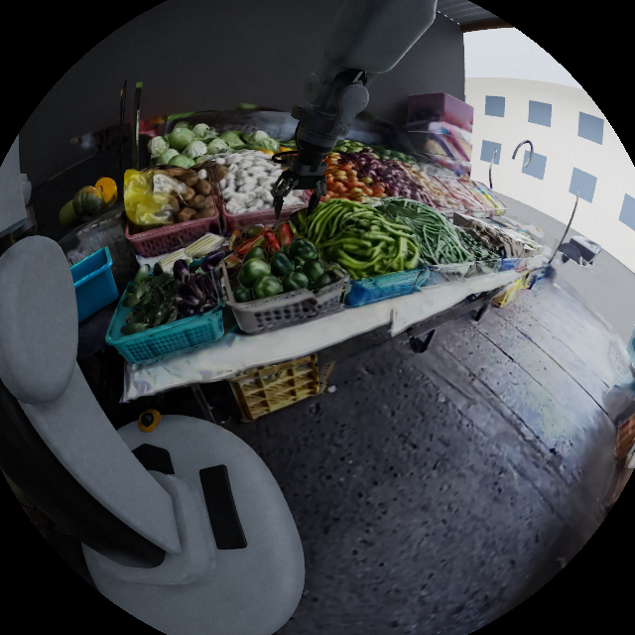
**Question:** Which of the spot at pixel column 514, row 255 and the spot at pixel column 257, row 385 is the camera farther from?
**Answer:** The spot at pixel column 514, row 255

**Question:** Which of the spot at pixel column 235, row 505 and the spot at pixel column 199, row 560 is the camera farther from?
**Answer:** The spot at pixel column 235, row 505

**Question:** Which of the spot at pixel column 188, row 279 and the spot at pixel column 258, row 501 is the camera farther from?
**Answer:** The spot at pixel column 188, row 279

